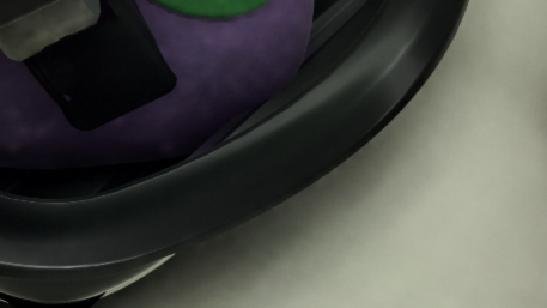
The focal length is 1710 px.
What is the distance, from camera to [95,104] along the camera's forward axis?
302mm

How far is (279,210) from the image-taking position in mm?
331

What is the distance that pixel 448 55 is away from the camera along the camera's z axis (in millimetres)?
370

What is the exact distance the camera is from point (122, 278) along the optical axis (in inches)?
11.99

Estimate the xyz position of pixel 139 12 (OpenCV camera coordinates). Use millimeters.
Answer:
(-23, -24, 293)

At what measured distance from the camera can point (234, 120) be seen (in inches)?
12.35

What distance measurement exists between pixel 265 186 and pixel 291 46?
3.3 centimetres

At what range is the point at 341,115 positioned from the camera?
0.305m

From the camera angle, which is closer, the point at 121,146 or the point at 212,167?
the point at 212,167

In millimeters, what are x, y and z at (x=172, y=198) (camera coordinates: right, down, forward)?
(-17, 7, 285)

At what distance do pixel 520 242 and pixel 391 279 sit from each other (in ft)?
0.091

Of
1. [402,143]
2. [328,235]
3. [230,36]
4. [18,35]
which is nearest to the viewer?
[18,35]

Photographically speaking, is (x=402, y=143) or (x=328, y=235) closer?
(x=328, y=235)

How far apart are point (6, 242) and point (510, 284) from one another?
0.320 ft

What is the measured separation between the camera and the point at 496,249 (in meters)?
0.326

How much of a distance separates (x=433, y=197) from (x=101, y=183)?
6.5 cm

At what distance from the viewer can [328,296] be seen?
314 mm

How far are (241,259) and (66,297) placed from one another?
0.119 feet

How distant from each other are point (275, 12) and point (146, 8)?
0.081ft

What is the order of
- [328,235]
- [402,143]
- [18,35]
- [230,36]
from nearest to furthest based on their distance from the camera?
[18,35], [230,36], [328,235], [402,143]

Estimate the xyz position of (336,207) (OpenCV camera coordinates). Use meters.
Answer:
(0.012, 0.010, 0.332)

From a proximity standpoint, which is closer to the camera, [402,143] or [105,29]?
[105,29]

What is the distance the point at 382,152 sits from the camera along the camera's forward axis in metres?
0.345
